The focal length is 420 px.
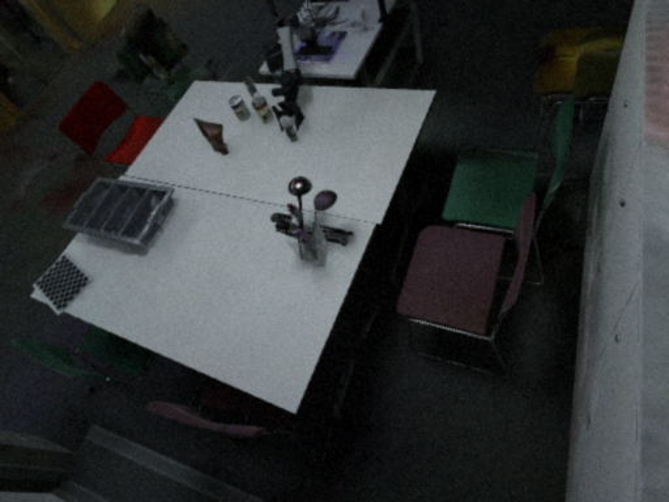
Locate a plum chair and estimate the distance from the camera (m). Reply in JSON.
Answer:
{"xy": [439, 275], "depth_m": 1.764}

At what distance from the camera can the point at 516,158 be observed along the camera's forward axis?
1953mm

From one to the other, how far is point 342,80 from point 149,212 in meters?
1.421

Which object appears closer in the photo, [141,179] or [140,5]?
[141,179]

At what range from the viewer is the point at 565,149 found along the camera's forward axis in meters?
1.540

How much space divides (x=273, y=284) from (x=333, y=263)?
250 mm

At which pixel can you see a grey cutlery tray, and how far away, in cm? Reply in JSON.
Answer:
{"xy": [126, 212], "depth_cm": 203.6}

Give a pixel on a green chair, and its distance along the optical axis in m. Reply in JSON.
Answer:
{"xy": [481, 169], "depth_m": 1.976}

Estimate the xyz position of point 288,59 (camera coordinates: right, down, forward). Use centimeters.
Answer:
(-21.4, -88.1, 193.4)

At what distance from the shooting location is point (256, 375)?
145.8 centimetres

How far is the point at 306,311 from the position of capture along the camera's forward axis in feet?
5.020

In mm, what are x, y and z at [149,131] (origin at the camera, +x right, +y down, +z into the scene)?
(-1294, -837, 2940)

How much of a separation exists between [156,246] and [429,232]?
1.244 meters

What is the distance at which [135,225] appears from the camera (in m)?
1.951

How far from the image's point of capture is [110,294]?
6.082ft

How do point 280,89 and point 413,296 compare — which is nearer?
point 413,296

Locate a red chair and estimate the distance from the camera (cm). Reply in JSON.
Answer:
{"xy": [106, 102], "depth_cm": 292.5}

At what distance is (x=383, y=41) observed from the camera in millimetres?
2702

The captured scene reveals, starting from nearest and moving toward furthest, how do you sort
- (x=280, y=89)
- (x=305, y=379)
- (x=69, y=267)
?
(x=305, y=379) < (x=280, y=89) < (x=69, y=267)

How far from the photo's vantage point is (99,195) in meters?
2.164

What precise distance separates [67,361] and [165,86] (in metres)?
2.114
